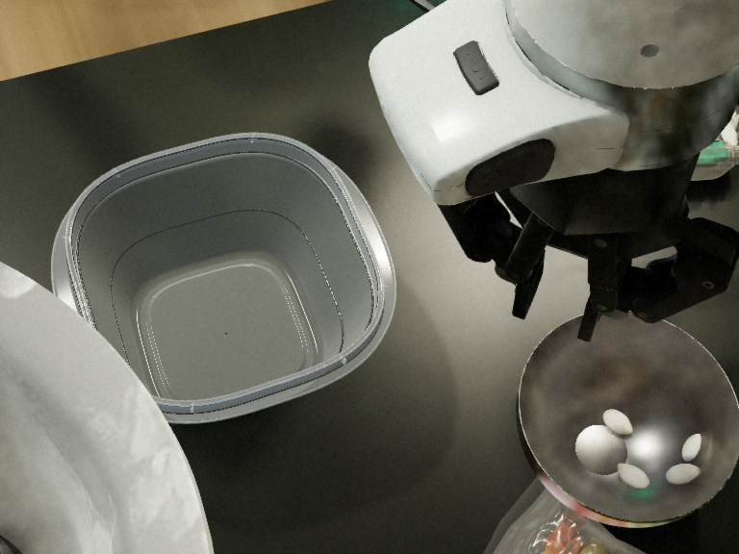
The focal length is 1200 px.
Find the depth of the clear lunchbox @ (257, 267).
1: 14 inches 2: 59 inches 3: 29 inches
3
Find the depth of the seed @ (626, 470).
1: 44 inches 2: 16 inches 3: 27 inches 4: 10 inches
3
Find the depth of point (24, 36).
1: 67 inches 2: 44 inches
1
